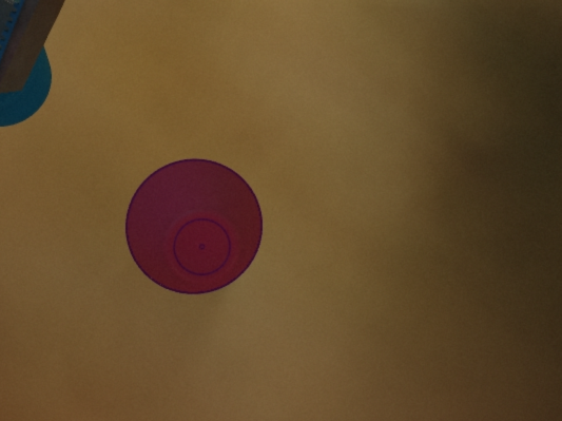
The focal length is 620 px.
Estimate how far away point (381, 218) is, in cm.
42.1
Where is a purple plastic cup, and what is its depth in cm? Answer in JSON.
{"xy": [197, 218], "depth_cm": 42.2}
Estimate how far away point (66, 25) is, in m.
0.45
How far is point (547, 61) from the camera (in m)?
0.44
